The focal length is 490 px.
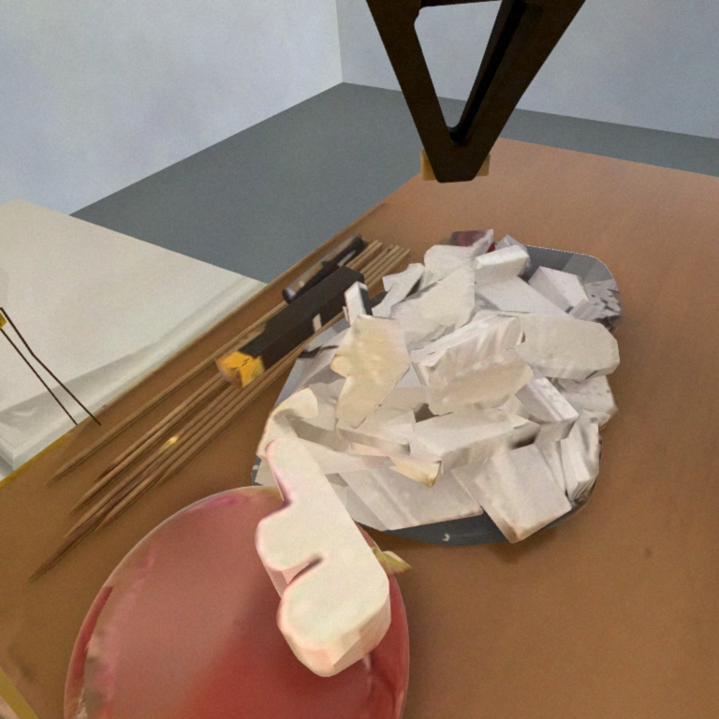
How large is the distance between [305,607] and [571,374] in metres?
0.152

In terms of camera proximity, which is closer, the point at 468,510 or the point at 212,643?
the point at 212,643

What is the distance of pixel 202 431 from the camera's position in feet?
0.742

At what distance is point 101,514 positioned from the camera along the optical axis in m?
0.200

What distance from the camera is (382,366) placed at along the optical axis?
204 millimetres

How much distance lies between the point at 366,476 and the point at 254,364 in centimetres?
8.9

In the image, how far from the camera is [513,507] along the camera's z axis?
174mm

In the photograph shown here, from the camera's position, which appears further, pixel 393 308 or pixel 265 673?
pixel 393 308

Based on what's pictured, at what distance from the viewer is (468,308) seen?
0.231m

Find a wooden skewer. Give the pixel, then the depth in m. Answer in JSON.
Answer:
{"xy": [169, 427], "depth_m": 0.230}

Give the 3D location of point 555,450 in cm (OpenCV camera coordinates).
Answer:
(7.7, 3.6, 19.1)

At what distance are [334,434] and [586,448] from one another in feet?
0.324

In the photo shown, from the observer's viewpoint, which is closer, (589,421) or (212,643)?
(212,643)

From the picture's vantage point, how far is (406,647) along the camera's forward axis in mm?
143

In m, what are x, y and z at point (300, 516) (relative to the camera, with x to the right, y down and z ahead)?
(-0.016, 0.043, 0.134)

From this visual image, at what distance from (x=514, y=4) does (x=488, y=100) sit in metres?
0.031

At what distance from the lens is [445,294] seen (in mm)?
240

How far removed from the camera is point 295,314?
25.9cm
